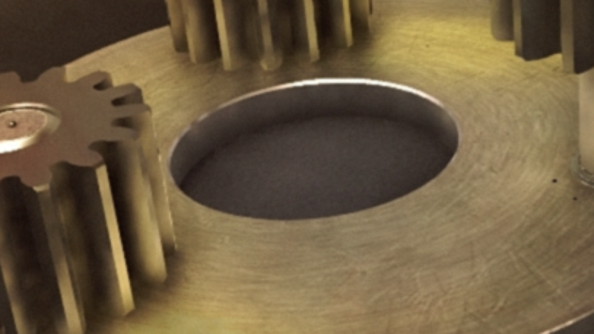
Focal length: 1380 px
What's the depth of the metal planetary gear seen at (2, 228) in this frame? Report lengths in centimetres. 18.8
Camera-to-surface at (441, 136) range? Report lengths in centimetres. 25.3
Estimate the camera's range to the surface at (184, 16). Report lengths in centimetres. 27.2
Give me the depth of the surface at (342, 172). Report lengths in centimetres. 24.8
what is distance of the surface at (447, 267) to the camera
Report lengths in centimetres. 20.2
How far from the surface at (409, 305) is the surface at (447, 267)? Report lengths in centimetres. 1.1
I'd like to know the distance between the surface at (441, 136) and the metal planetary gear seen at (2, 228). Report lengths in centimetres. 9.4
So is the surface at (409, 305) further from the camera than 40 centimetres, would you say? No
